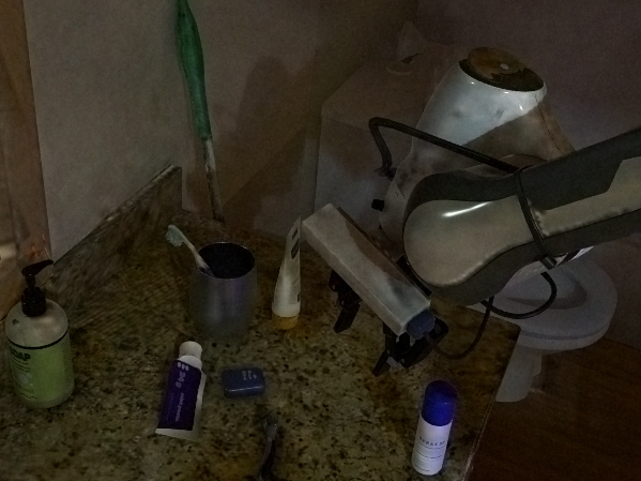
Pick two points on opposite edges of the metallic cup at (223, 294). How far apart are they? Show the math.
Physical size ≈ 12.4 cm
Edge pixels: (223, 242), (223, 338)
Size in the image = 338 - 242 = 96 px
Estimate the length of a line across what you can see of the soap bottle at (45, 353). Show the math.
Physical size ≈ 6.6 cm
Edge pixels: (9, 358), (70, 350)
Size in the image = √((70 - 9)² + (358 - 350)²) = 62 px
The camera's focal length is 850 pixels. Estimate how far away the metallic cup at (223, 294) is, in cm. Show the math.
Distance = focal length × physical size / size in the image = 850 × 12.4 / 96 = 109.8 cm
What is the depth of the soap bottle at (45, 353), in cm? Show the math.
Distance = focal length × physical size / size in the image = 850 × 6.6 / 62 = 90.5 cm
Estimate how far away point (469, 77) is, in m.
0.66
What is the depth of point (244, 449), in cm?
97.5
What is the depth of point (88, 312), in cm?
113.0
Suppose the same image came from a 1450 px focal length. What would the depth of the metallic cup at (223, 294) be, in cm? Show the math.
Distance = focal length × physical size / size in the image = 1450 × 12.4 / 96 = 187.3 cm
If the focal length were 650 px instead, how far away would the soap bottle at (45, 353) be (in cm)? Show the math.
Distance = focal length × physical size / size in the image = 650 × 6.6 / 62 = 69.2 cm
